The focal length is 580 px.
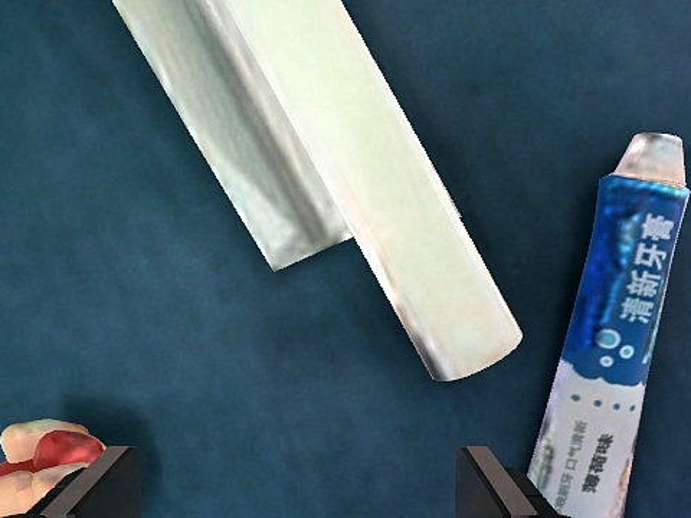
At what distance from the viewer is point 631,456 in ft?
0.87

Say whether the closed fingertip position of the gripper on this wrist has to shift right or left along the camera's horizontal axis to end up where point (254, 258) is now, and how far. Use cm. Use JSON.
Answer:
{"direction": "left", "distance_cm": 3.0}

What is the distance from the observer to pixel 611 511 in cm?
26.9

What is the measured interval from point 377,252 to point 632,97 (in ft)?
0.47

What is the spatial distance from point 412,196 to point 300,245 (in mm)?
57

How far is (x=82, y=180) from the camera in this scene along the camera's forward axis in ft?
0.86

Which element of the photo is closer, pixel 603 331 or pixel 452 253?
pixel 452 253

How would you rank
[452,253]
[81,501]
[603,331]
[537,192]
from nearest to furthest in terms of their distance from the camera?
[81,501]
[452,253]
[603,331]
[537,192]

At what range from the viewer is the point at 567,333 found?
26.4cm

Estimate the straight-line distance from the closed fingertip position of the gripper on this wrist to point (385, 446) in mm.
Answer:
133

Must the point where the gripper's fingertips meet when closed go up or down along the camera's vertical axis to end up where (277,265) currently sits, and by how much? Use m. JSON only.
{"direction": "up", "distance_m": 0.053}

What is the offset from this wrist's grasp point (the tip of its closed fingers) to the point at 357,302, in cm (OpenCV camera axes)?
(1.7, -3.5, 12.3)

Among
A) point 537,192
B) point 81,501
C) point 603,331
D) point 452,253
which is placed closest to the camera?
point 81,501

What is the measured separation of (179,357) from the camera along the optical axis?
10.54 inches

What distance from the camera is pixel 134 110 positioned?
10.37 inches

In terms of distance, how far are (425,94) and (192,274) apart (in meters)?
0.14

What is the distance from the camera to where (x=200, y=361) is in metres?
0.27

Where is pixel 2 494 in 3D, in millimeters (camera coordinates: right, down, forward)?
(-122, 84, 204)

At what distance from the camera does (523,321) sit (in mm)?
273

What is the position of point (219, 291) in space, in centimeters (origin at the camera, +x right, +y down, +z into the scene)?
(-5.8, 1.5, 26.7)

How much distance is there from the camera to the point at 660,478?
0.912ft

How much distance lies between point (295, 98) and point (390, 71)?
0.192 feet

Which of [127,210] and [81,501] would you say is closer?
[81,501]

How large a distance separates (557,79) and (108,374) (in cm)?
24.7

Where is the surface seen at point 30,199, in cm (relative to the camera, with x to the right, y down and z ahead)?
(-14.4, -2.7, 26.3)

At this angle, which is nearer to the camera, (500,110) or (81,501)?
(81,501)

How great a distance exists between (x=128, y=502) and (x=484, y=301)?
0.490 feet
